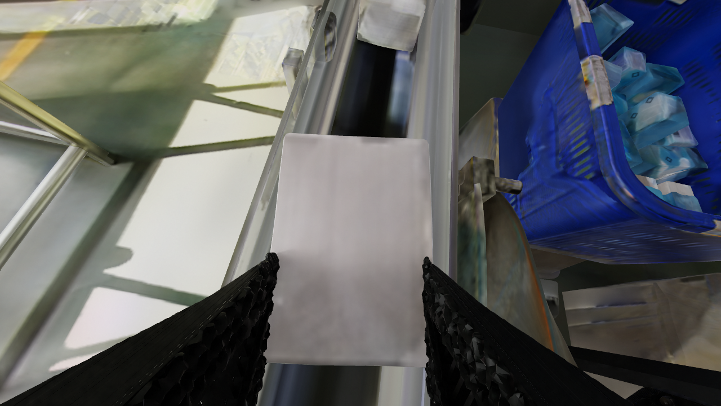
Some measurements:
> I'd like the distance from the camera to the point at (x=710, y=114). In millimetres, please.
649 millimetres
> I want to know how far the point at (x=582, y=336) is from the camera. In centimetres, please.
96.4 centimetres
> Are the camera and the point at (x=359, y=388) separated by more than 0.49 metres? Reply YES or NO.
NO
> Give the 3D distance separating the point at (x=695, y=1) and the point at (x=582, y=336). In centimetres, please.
108.1 centimetres
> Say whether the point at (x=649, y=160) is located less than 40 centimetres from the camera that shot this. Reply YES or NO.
NO
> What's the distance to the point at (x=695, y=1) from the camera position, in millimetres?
648 millimetres
